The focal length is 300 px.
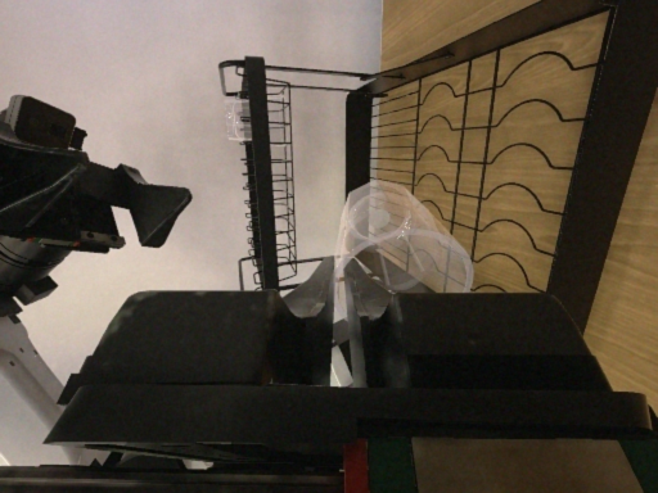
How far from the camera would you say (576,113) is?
24.5cm

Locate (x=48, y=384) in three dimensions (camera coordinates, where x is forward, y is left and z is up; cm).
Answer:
(30.0, 28.2, -13.9)

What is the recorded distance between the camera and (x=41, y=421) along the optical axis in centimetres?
28.1

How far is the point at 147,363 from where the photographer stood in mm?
33

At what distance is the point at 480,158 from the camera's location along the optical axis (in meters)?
0.344

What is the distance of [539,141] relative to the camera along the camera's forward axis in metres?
0.276

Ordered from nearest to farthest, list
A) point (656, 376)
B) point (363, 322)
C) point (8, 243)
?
point (363, 322) < point (656, 376) < point (8, 243)

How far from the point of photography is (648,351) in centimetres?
21.7

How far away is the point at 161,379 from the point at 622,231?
1.006ft

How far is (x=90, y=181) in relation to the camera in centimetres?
28.8

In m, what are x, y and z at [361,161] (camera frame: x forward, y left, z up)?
(0.558, -0.061, 0.160)

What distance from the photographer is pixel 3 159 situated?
22.5 cm

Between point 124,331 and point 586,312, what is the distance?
0.293m

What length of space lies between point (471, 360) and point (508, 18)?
283 millimetres

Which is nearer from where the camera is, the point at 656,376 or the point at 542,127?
the point at 656,376

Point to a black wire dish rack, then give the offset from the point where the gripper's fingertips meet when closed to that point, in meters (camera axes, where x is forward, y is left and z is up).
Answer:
[599, 215], offset (0.052, -0.175, 0.026)

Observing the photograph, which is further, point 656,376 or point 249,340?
point 656,376

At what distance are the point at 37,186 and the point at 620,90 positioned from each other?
377 millimetres
